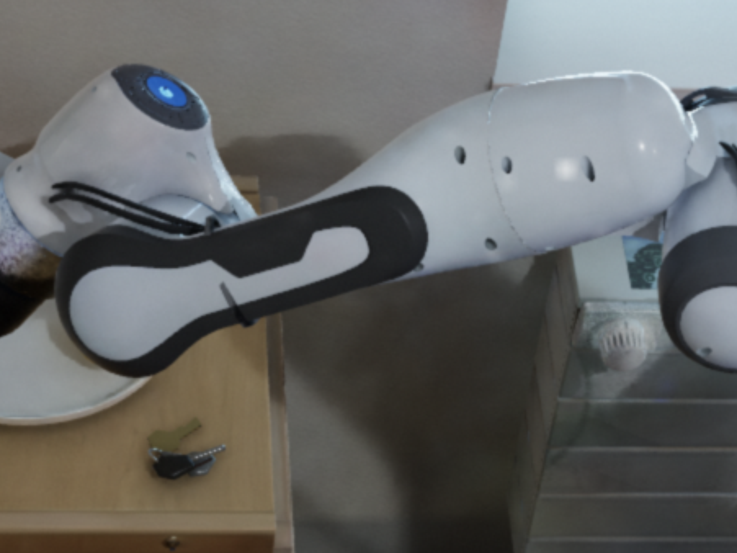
Estimate the distance between the camera and the spot at x=494, y=43. Reply in plain English.
=> The camera sees the spot at x=494, y=43 at a depth of 7.6ft.
quick q: the spot at x=72, y=512 under 4.6ft from the cam?
=> No
Determine whether the spot at x=59, y=66 or the spot at x=499, y=234 is closer to the camera. Reply in plain English.
=> Of the spot at x=59, y=66 and the spot at x=499, y=234, the camera is closer to the spot at x=499, y=234.
